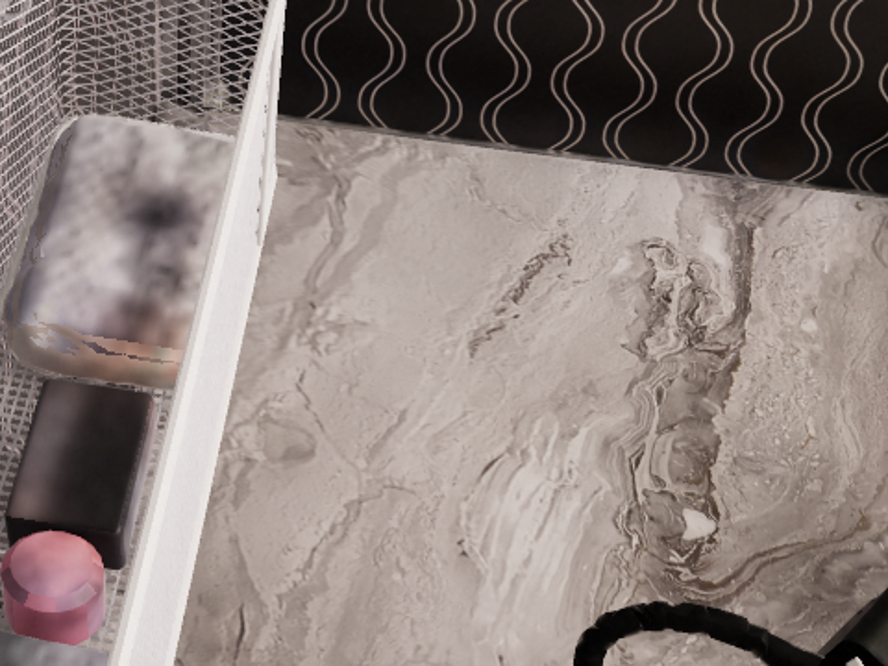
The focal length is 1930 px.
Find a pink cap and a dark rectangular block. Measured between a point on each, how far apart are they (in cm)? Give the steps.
Pink cap: at (60, 568), depth: about 54.8 cm
Dark rectangular block: at (98, 428), depth: about 59.1 cm
Offset across the image: about 3.8 cm
Depth offset = 59.1 - 54.8 = 4.3 cm
Straight-line distance = sqrt(offset across the image^2 + depth offset^2) = sqrt(3.8^2 + 4.3^2) = 5.7 cm
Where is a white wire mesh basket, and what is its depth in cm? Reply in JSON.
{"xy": [172, 550], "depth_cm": 53.1}
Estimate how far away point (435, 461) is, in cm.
102.9
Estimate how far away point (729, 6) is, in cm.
119.5
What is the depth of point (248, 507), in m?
0.996
